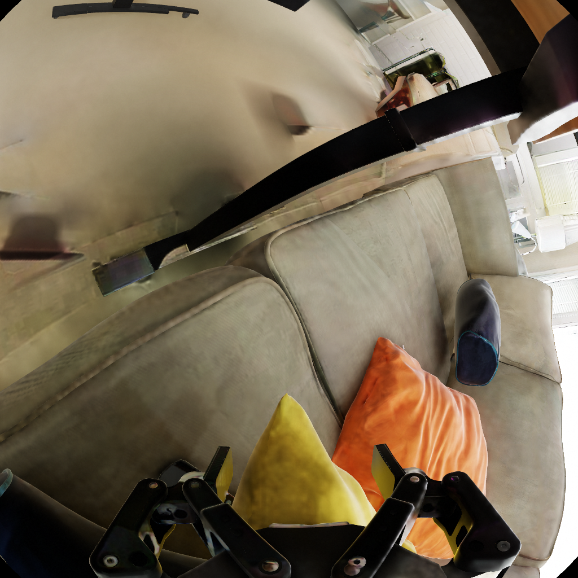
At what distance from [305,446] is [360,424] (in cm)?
24.9

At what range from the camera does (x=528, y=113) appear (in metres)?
0.142

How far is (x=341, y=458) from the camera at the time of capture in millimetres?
342

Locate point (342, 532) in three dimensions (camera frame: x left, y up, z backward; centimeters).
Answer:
(-1.9, -8.8, -6.8)

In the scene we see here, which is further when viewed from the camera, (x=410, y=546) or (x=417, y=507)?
(x=410, y=546)

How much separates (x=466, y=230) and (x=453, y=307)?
1.371 feet

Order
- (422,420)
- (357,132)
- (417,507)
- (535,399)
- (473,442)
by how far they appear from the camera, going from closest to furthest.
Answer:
1. (417,507)
2. (357,132)
3. (422,420)
4. (473,442)
5. (535,399)

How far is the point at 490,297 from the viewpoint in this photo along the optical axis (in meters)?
0.598

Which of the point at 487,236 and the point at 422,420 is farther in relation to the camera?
the point at 487,236

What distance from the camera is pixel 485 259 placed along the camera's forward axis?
1058 millimetres

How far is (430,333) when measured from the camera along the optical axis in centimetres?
61.0

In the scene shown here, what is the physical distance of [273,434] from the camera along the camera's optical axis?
135mm

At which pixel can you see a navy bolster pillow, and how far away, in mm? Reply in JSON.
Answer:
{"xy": [468, 340], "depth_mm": 533}

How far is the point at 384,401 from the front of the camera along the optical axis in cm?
34.8

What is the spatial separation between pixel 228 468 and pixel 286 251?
27.4 cm

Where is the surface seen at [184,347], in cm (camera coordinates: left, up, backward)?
(10.0, -5.6, -24.3)

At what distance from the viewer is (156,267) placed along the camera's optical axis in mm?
616

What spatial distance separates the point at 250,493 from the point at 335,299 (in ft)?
0.986
